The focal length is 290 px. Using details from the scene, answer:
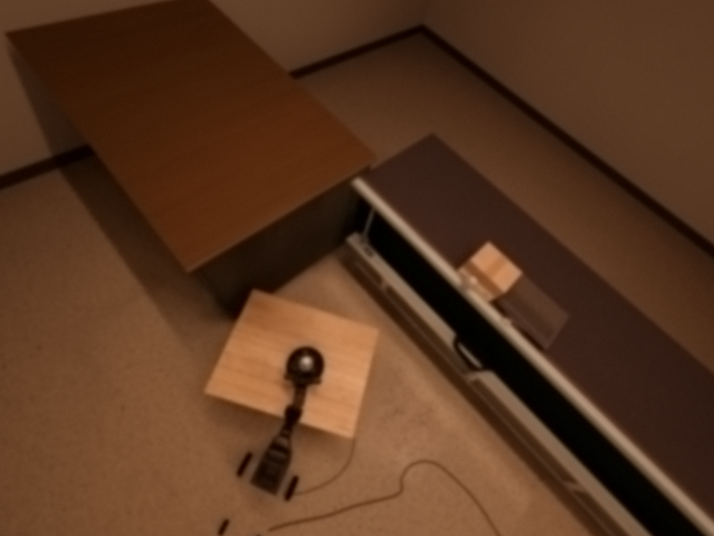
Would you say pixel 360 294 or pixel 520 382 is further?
pixel 360 294

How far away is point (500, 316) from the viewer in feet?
4.980

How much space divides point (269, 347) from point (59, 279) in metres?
1.659

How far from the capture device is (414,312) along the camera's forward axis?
190.1 cm

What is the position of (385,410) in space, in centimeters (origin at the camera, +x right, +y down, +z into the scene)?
(20.2, 99.3, 200.0)

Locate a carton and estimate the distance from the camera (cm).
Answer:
[501, 272], 146.1 cm

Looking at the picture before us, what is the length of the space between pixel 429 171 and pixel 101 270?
2.406 meters

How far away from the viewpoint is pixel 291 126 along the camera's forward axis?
65.82 inches

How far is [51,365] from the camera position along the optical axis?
1760mm

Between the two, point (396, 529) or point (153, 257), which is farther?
point (153, 257)

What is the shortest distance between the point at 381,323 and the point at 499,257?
3.470ft

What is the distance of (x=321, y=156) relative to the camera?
5.303 ft

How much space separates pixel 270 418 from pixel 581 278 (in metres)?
2.110

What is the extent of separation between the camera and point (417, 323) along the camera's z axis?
1.959 m

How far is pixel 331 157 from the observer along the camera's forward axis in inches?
64.08

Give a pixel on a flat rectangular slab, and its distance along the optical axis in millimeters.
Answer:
[536, 323], 1475 millimeters

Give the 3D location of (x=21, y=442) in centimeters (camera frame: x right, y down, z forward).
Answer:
(-189.0, 98.0, 158.7)

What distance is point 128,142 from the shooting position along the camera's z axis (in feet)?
4.686

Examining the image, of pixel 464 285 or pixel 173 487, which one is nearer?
pixel 464 285
